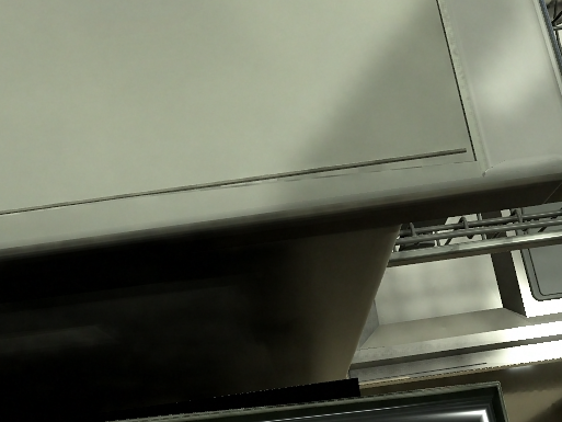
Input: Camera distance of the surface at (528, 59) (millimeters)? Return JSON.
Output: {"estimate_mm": 253}
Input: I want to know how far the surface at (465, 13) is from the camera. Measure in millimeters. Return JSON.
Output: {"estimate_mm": 260}
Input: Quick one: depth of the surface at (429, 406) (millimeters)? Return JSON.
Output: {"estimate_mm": 209}
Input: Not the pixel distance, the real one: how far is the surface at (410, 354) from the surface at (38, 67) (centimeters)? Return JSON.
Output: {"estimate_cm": 67.6}
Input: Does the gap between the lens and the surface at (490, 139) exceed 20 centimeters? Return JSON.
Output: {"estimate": true}
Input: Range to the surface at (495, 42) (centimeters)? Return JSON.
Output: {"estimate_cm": 25.6}
